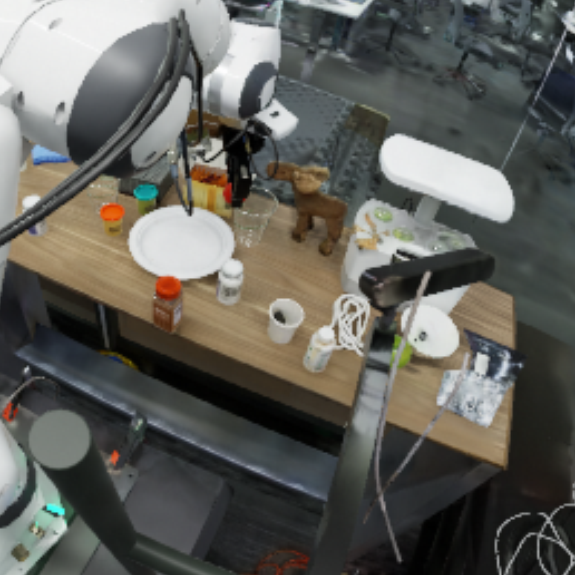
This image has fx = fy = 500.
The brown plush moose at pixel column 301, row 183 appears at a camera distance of 99 centimetres.
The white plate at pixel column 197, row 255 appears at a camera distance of 101 centimetres.
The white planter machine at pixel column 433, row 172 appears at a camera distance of 83 centimetres.
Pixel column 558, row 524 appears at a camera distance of 85 centimetres.
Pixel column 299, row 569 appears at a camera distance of 158 centimetres.
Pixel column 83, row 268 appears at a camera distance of 93 centimetres.
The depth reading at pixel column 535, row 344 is 117 centimetres.
